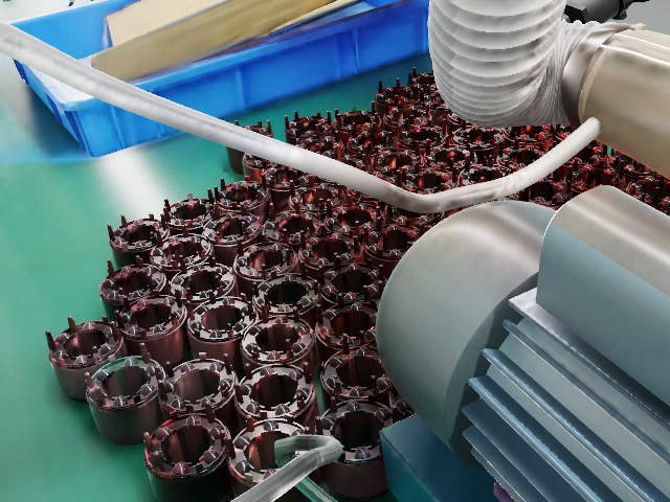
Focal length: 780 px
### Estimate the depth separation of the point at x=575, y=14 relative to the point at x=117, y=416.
Close to 36.1 cm.

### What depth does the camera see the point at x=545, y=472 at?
29.0 cm.

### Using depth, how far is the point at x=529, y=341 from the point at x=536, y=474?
Somewhere around 4.9 cm.

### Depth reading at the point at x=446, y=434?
It's roughly 32.9 cm from the lens.

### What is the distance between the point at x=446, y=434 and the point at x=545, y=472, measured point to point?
The distance is about 5.0 cm.

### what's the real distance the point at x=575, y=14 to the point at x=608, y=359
I'd say 65.2 cm.

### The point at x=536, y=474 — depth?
I'd say 29.0 cm.

